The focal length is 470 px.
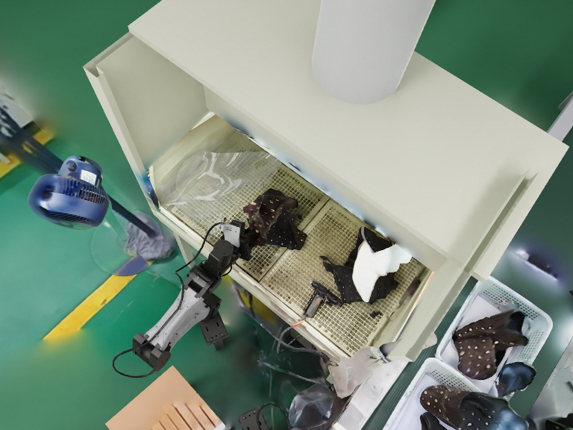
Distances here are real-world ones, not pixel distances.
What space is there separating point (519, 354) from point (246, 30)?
144.9 centimetres

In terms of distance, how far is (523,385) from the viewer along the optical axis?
62.42 inches

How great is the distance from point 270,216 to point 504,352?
99.0 cm

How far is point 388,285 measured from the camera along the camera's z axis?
1.71 m

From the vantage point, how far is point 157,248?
2.50 m

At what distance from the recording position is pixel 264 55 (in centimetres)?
112.6

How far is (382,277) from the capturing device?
5.628ft

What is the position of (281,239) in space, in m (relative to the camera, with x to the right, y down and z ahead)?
(-0.018, 0.091, 1.764)

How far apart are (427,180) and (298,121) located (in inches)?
12.30

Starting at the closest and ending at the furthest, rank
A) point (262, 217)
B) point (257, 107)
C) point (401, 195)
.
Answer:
1. point (401, 195)
2. point (257, 107)
3. point (262, 217)

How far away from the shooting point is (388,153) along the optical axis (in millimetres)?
1037

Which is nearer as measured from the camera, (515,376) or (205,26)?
(205,26)

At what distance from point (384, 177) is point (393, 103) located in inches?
7.91

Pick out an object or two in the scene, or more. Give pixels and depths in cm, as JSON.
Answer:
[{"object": "blue electric fan", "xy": [132, 236], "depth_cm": 248.0}, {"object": "clear plastic bag", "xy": [192, 182], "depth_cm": 184.3}, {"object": "white mesh basket", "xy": [442, 379], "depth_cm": 165.6}]

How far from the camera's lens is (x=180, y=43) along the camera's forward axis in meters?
1.12

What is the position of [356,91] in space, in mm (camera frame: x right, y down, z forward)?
(156, -275, 1045)

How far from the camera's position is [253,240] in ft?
4.95

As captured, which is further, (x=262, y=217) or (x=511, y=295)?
(x=511, y=295)
